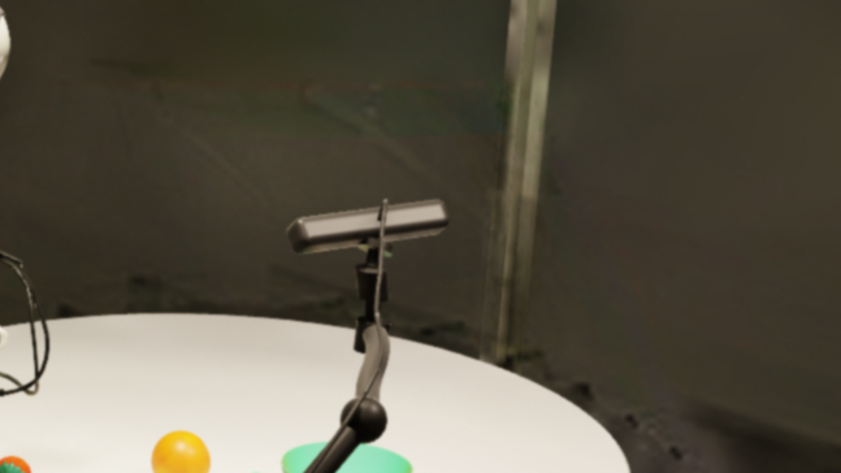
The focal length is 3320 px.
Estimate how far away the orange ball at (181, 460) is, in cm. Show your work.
Physical span ≈ 7.0 cm
Opposite edges: (151, 460), (210, 460)
Apparent span = 210 - 151 = 59 px
Depth = focal length * physical span / apparent span = 3320 * 7.0 / 59 = 393.9 cm
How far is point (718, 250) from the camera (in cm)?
444.0
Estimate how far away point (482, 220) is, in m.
4.477
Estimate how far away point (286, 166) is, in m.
4.491
